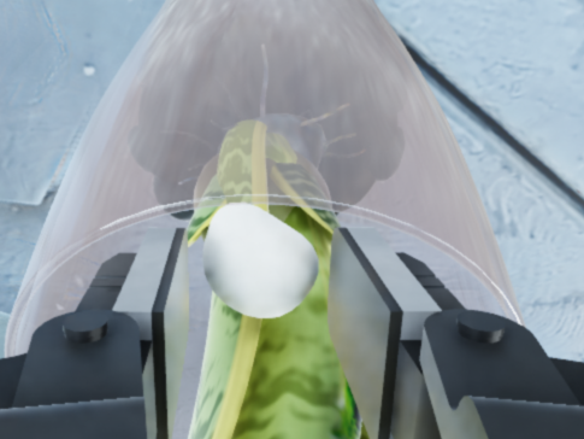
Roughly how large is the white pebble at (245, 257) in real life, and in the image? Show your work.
Physical span ~ 2.2 cm
Endpoints: (207, 233), (305, 295)
Span in the image = sqrt((305 - 207)**2 + (295 - 233)**2) = 116 px
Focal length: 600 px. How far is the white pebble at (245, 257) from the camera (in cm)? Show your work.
Distance from the camera = focal length * physical span / span in the image = 600 * 2.2 / 116 = 11.4 cm
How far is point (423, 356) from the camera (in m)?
0.07
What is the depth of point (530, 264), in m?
0.34
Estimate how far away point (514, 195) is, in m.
0.31
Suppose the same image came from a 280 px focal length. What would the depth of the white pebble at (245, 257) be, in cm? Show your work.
Distance from the camera = focal length * physical span / span in the image = 280 * 2.2 / 116 = 5.3 cm
